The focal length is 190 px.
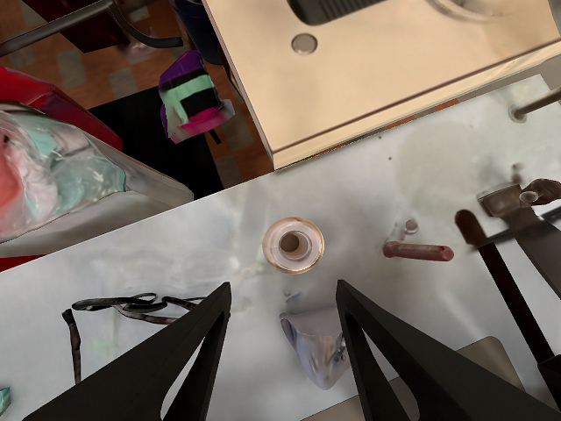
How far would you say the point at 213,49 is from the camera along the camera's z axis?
99.1cm

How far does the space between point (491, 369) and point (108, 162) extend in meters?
0.558

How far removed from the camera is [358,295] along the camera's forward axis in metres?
0.085

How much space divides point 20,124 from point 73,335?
0.283 m

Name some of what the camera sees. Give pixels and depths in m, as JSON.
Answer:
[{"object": "beige thread cone", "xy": [291, 246], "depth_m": 0.157}, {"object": "dull red spool pin", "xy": [434, 253], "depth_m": 0.150}, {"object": "dark metal bobbin winder", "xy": [543, 250], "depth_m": 0.211}, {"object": "black looped strip", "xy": [139, 304], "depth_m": 0.168}]

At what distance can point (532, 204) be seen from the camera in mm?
209

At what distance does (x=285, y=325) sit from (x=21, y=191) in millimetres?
451

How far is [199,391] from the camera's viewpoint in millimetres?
77

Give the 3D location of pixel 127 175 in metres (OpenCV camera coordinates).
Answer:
(-0.239, -0.054, 0.296)

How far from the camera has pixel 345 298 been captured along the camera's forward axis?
0.093m

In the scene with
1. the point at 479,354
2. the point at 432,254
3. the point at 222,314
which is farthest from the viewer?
the point at 479,354

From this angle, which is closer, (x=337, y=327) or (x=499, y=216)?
(x=337, y=327)

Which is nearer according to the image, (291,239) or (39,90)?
(291,239)

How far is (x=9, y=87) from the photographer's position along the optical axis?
14.75 inches

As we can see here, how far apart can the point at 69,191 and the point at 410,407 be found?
0.523 m

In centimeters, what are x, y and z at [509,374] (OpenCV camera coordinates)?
(23.9, 17.2, 19.8)

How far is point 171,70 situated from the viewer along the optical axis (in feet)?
1.813

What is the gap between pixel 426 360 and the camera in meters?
0.049
